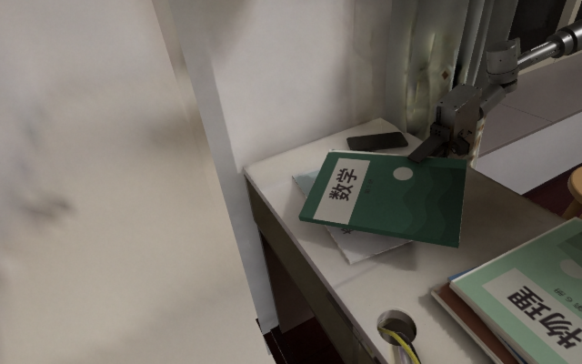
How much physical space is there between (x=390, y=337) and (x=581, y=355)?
0.717 feet

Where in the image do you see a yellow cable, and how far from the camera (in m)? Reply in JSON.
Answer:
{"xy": [393, 334], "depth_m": 0.463}

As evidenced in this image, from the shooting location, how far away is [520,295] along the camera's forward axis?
0.444 metres

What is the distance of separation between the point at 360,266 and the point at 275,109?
425mm

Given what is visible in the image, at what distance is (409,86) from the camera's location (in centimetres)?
84.0

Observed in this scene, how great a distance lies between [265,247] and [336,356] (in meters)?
0.516

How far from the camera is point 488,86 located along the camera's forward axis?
2.328ft

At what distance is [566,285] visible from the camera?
1.474 ft

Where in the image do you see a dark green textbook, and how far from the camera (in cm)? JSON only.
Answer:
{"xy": [382, 194], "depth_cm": 59.6}

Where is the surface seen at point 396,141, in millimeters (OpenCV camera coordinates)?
(267, -102, 847)

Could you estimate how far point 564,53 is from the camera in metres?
0.695

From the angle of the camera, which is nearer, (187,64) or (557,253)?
(557,253)

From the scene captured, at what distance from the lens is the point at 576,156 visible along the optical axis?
1.789m

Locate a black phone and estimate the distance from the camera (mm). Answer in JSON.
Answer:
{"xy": [353, 143], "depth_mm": 861}

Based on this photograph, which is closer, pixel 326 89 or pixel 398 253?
pixel 398 253

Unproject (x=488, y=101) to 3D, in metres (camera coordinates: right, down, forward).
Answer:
(0.403, -0.164, 0.684)

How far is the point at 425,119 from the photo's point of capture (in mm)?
840

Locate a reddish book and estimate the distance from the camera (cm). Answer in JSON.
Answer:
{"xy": [477, 330], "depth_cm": 43.6}

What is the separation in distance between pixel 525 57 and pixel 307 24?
1.505ft

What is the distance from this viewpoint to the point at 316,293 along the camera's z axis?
721 millimetres

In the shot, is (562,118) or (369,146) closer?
(369,146)
